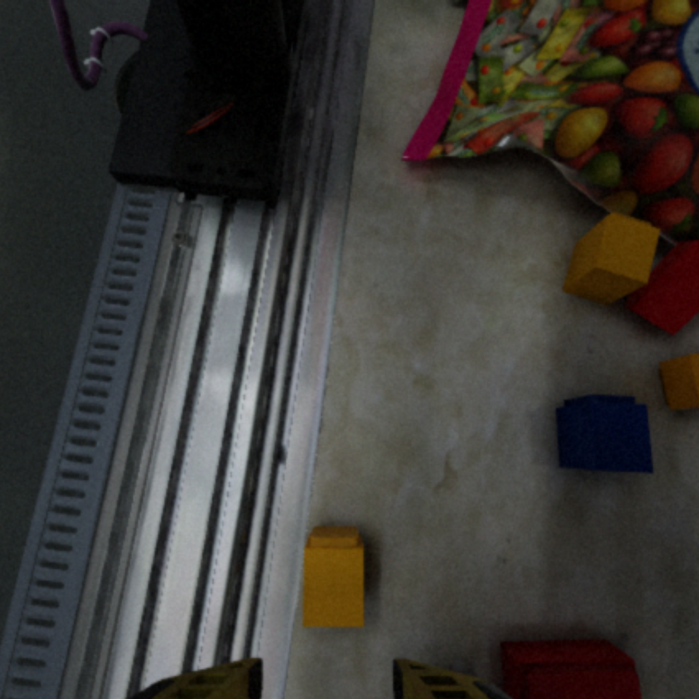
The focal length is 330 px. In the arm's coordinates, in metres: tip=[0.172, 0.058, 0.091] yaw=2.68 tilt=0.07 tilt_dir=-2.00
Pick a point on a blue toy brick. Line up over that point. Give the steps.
Blue toy brick: at (601, 444)
Spot straight below the gripper: (330, 618)
Error right in the image ≈ 0.151 m
Error up in the image ≈ 0.087 m
Image right, in the arm's axes = (cos(yaw), sin(yaw)) = (cos(2.68), sin(2.68)) = (-0.895, 0.445)
Image up, in the arm's axes = (-sin(yaw), cos(yaw)) = (-0.445, -0.895)
Move = error right × image right + error up × image up = 0.151 × (-0.895, 0.445) + 0.087 × (-0.445, -0.895) = (-0.174, -0.011) m
New position = tip + move = (0.172, 0.058) + (-0.174, -0.011) = (-0.002, 0.047) m
Length of the move = √((-0.174)² + (-0.011)²) = 0.174 m
Lined up before the move (within 0.02 m)? 0.174 ≥ 0.02, so no
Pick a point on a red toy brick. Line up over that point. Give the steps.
Red toy brick: at (538, 678)
Spot straight below the gripper: (330, 618)
Error right in the image ≈ 0.109 m
Error up in the image ≈ -0.033 m
Image right, in the arm's axes = (cos(yaw), sin(yaw)) = (cos(2.68), sin(2.68)) = (-0.895, 0.445)
Image up, in the arm's axes = (-sin(yaw), cos(yaw)) = (-0.445, -0.895)
Move = error right × image right + error up × image up = 0.109 × (-0.895, 0.445) + (-0.033) × (-0.445, -0.895) = (-0.083, 0.078) m
New position = tip + move = (0.172, 0.058) + (-0.083, 0.078) = (0.089, 0.136) m
Length of the move = √((-0.083)² + 0.078²) = 0.114 m
Lined up before the move (within 0.02 m)? 0.114 ≥ 0.02, so no
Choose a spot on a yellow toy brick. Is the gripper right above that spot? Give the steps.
Yellow toy brick: at (615, 242)
Spot straight below the gripper: (330, 618)
Error right in the image ≈ 0.175 m
Error up in the image ≈ 0.210 m
Image right, in the arm's axes = (cos(yaw), sin(yaw)) = (cos(2.68), sin(2.68)) = (-0.895, 0.445)
Image up, in the arm's axes = (-sin(yaw), cos(yaw)) = (-0.445, -0.895)
Move = error right × image right + error up × image up = 0.175 × (-0.895, 0.445) + 0.210 × (-0.445, -0.895) = (-0.250, -0.110) m
New position = tip + move = (0.172, 0.058) + (-0.250, -0.110) = (-0.078, -0.052) m
Length of the move = √((-0.250)² + (-0.110)²) = 0.273 m
Lined up (within 0.02 m)? 0.273 ≥ 0.02, so no
